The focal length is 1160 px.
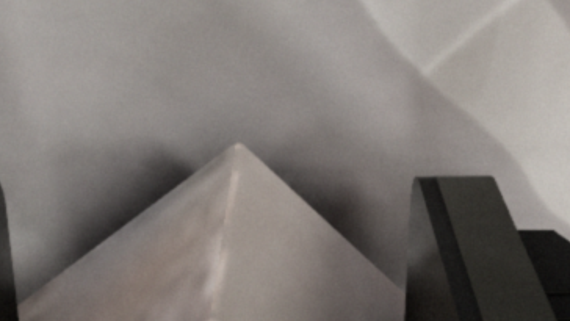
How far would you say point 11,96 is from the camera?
11.3 cm

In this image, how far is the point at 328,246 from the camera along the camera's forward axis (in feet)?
0.350

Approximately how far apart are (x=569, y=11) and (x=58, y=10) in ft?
0.155

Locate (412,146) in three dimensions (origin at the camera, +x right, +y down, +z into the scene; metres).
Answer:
(0.013, -0.001, 0.117)

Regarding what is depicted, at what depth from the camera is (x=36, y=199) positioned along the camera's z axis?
121mm

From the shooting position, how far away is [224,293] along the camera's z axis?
3.54 inches

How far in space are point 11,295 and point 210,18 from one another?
0.032 meters

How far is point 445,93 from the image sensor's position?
0.372 ft

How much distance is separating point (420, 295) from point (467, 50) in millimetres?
25

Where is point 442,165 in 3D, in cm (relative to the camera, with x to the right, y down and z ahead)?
(1.6, 0.0, 11.9)

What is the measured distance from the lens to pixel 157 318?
0.305 feet

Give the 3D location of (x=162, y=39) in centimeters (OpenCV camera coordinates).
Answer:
(-1.2, -1.1, 11.0)

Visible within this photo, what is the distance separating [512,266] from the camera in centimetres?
8.5

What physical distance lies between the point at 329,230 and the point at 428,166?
0.63 inches

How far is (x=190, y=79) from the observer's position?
11.2 centimetres

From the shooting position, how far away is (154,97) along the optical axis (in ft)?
0.373

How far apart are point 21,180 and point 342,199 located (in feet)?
0.109
